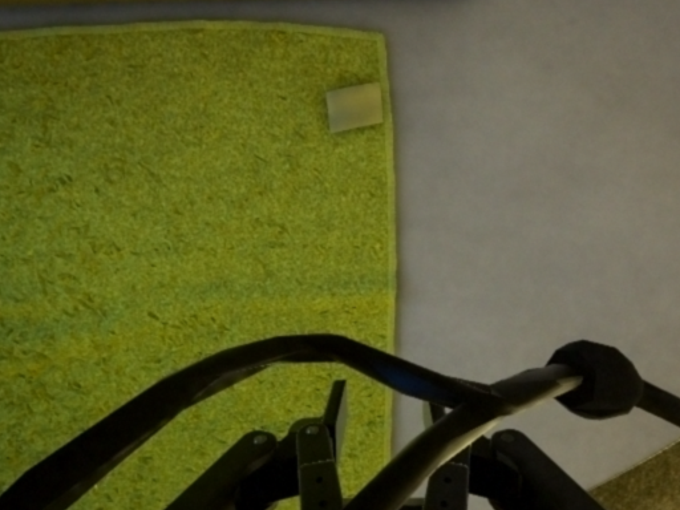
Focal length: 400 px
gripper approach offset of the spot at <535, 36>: 61 millimetres
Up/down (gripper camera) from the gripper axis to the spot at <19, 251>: up
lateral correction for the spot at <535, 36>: right
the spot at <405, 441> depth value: 273 millimetres
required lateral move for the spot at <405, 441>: right
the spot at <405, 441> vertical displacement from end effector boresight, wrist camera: down: 72 millimetres
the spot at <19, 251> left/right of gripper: left
